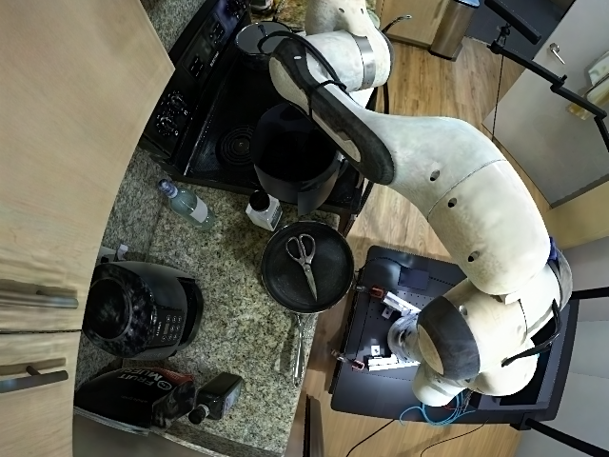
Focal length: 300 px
<question>depth of the white container at pixel [271, 215]
Round it.</question>
<answer>82 centimeters</answer>
<question>Which one is less deep in the scene, the pan at pixel [293, 285] or the dark round container at pixel [293, 162]?</question>
<answer>the dark round container</answer>
<question>The dark bottle at pixel [227, 389] is how far from the camera? Round it.</question>
<answer>67 centimeters</answer>
<question>How much distance separates the camera from the black air fryer at pixel [135, 327]? Round it.</question>
<answer>56 centimeters</answer>
<question>What is the distance between the camera and pixel [569, 341]? Round it.</question>
<answer>90 centimeters</answer>
<question>Tell me which of pixel [218, 275] and pixel [383, 70] sits nearer to the lens.</question>
<answer>pixel [383, 70]</answer>
